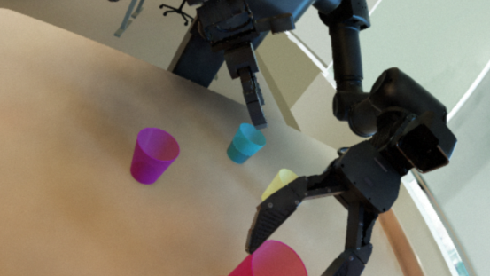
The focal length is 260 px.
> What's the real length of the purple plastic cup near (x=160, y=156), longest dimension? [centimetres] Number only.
10.1
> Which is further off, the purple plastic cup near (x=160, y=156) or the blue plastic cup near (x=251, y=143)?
blue plastic cup
